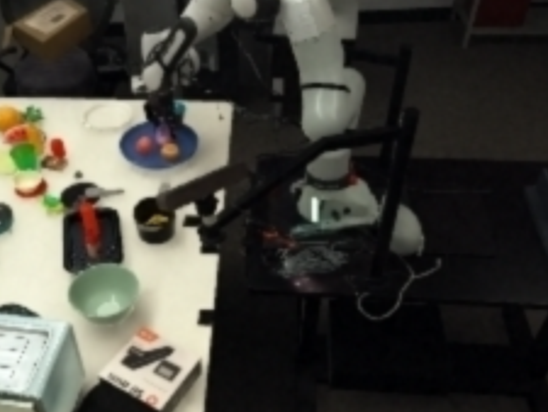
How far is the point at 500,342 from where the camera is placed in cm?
242.8

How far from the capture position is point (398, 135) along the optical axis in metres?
1.343

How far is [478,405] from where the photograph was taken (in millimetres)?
2211

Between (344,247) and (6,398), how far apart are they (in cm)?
96.2

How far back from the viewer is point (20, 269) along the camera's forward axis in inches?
61.48

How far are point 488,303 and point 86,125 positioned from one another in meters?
1.342

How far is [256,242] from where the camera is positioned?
1.737 metres

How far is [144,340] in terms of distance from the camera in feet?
4.391

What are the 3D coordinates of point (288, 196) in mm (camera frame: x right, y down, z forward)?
(38, -26, 1876)

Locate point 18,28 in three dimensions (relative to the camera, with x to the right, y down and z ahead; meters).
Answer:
(-1.087, -0.751, 2.592)

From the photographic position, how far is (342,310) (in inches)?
90.39

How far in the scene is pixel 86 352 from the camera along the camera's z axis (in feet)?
4.515
